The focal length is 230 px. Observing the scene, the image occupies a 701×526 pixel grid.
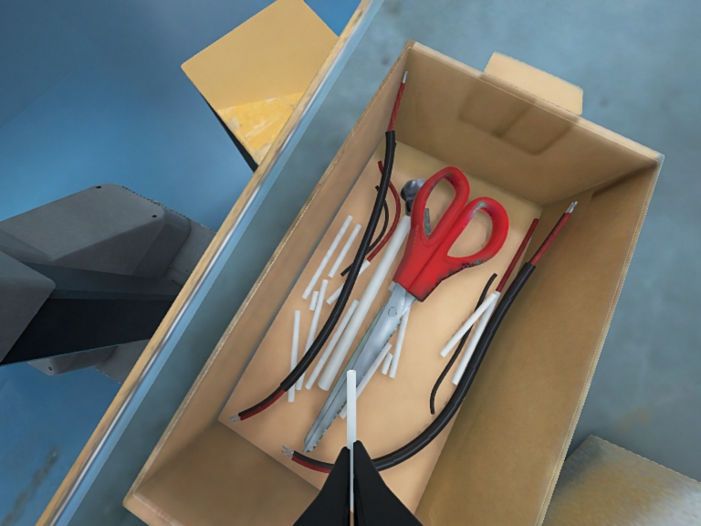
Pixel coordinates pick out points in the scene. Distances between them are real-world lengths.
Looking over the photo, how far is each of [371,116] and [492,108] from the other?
6.2 cm

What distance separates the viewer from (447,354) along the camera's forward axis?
141mm

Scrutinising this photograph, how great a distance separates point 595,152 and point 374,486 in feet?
0.543

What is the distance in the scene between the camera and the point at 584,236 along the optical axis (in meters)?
0.118

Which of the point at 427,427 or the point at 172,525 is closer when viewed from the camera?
the point at 172,525

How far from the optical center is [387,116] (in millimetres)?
145

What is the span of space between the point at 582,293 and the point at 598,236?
31 mm

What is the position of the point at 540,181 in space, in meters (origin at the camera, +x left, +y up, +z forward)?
(-0.114, 0.049, 0.140)

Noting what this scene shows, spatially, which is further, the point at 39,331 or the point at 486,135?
the point at 39,331

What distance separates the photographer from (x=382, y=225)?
15.5cm

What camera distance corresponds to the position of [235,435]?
132mm

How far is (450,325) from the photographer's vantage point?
0.144 m

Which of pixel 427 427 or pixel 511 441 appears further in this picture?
pixel 427 427

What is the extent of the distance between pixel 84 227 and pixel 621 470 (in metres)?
0.889

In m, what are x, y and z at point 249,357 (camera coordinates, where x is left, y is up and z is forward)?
(0.058, -0.054, 0.135)

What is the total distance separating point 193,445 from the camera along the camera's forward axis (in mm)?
111

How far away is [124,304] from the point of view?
45.8cm
